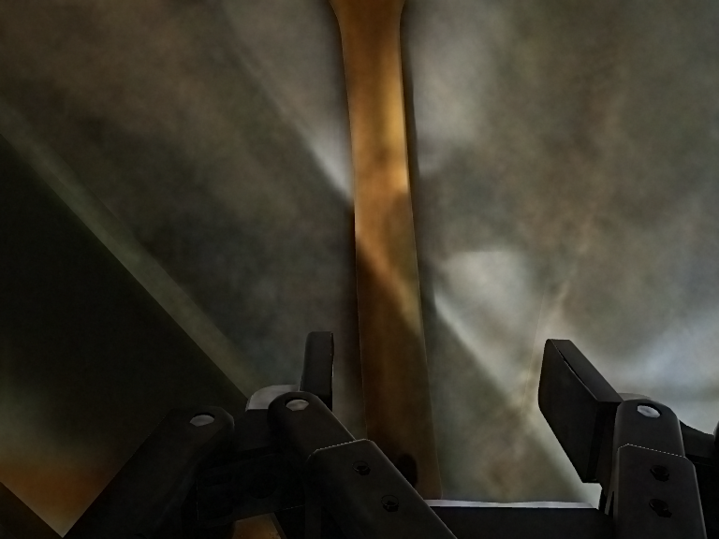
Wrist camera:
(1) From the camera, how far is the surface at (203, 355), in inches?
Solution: 9.4
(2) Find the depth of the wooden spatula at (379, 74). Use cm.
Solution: 22.6
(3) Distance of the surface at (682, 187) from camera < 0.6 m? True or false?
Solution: true
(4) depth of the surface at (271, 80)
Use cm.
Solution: 23.3
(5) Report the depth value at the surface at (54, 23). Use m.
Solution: 0.221
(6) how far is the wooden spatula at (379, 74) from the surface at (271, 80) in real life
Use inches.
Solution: 1.7
